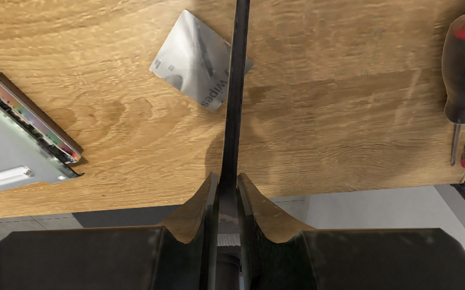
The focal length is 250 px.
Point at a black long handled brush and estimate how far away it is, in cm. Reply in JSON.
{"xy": [227, 225], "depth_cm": 17.2}
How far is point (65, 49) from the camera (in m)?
0.154
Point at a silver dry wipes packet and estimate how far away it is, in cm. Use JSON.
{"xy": [190, 45], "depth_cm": 15.1}
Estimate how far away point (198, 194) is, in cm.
10.7
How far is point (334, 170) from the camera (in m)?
0.238
